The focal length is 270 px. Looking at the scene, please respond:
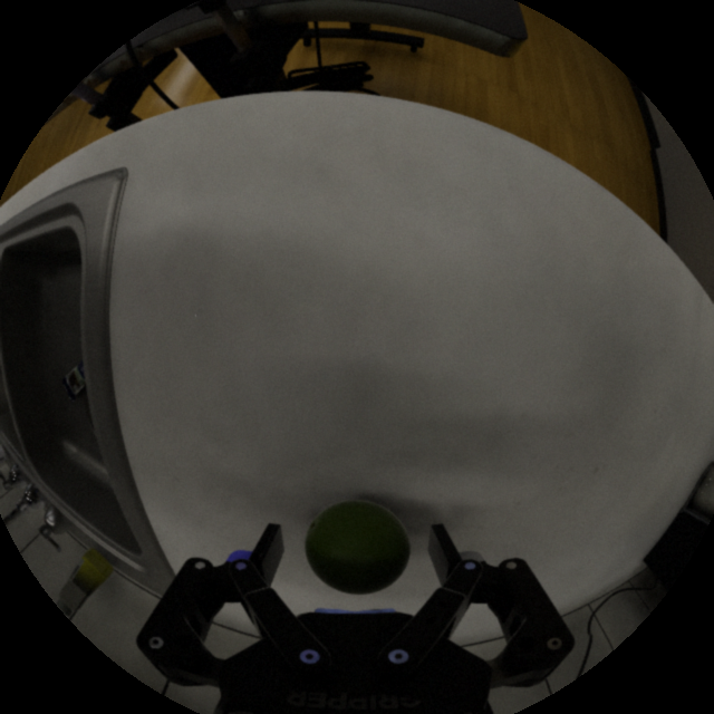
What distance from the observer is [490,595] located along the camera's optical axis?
0.243ft

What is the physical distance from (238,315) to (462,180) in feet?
0.45

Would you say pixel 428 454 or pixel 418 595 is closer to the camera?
pixel 428 454

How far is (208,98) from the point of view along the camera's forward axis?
0.74 metres

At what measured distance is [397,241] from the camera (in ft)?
0.39

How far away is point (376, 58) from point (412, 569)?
65.37 inches

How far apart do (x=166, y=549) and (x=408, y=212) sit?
367 millimetres

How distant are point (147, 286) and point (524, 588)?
24.2 centimetres

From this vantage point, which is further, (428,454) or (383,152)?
(428,454)

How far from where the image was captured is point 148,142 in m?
0.10

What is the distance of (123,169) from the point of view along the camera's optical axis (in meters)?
0.10

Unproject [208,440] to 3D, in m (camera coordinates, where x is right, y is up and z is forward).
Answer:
(-0.094, -0.053, 0.146)

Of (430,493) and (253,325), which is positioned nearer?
(253,325)

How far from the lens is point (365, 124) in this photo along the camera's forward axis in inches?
4.09

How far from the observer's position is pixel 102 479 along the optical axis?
0.977ft

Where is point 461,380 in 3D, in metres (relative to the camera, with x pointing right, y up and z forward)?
(0.055, -0.013, 0.134)

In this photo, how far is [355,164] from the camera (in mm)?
110

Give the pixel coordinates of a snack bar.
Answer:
(75,376)

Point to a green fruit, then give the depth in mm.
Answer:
(358, 557), 103 mm
